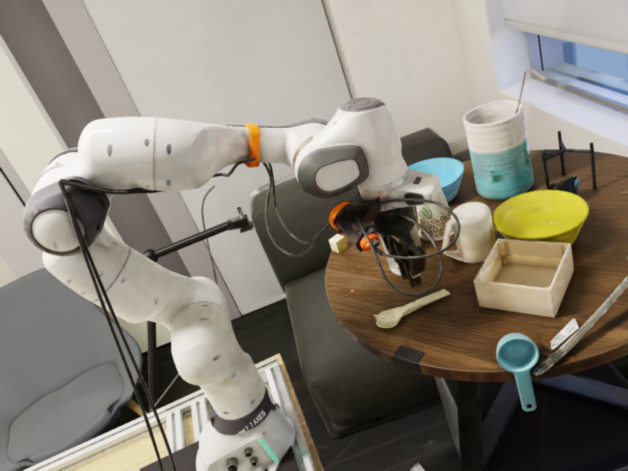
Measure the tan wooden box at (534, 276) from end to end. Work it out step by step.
Physical size ≈ 15.3 cm
Opposite edges: (480, 268), (569, 281)
Size in the image = √((569 − 480)² + (281 − 268)²) = 90 px
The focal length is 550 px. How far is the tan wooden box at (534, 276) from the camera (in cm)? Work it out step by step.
Distance from the camera = focal length × physical size / size in the image = 550 × 15.3 / 90 = 93.5 cm
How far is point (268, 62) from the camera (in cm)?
249.9
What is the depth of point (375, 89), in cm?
264.3
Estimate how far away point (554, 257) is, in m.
1.01
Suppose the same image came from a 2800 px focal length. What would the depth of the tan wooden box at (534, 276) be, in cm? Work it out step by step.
Distance from the camera = focal length × physical size / size in the image = 2800 × 15.3 / 90 = 476.0 cm
